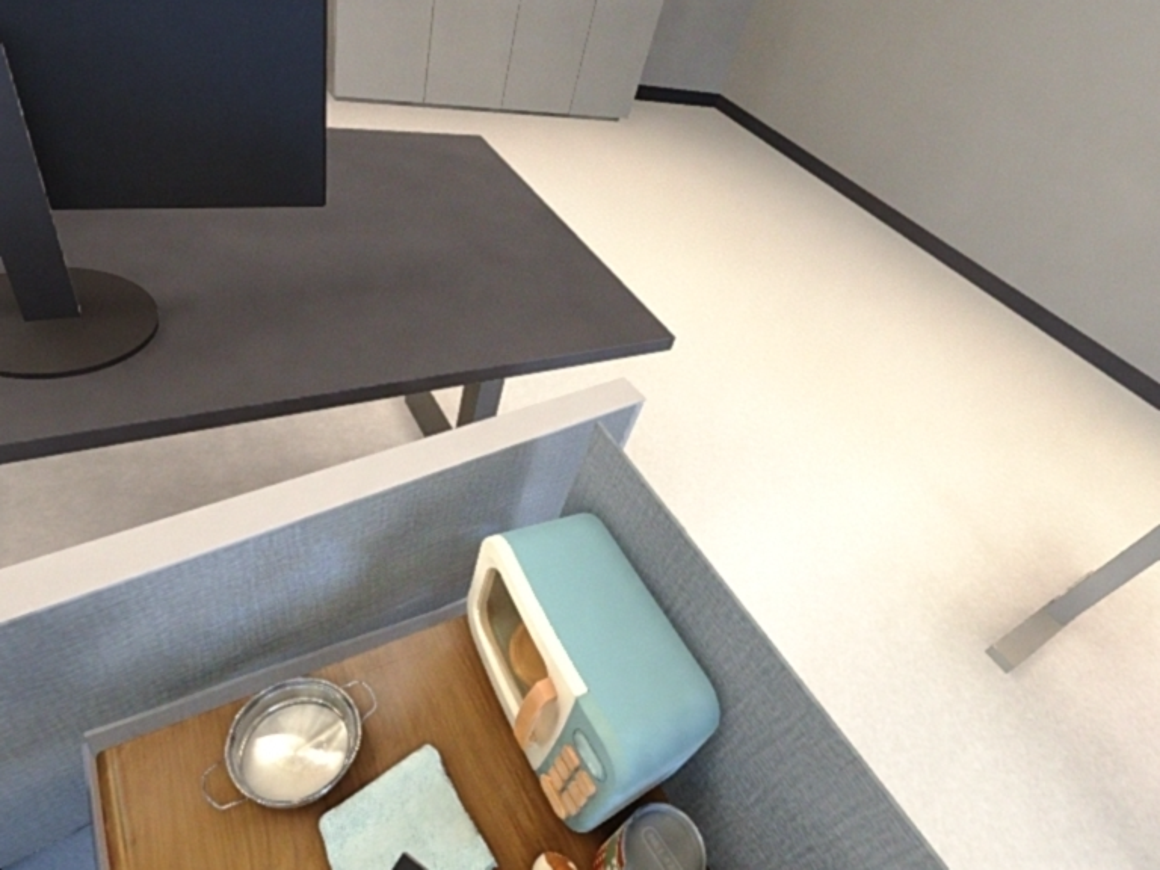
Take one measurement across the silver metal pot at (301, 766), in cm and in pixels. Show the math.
Actual span ≈ 9.8 cm
Opposite edges: (237, 715), (343, 774)
Span in the image = √((343 - 237)² + (774 - 715)²) = 121 px
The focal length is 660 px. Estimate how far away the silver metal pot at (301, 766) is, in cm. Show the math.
Distance from the camera = focal length × actual span / span in the image = 660 × 9.8 / 121 = 53.5 cm
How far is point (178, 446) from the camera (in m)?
1.54
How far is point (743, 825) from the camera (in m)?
0.52
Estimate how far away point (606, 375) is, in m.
2.19
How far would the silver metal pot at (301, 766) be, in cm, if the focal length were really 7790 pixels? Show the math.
Distance from the camera = focal length × actual span / span in the image = 7790 × 9.8 / 121 = 630.9 cm
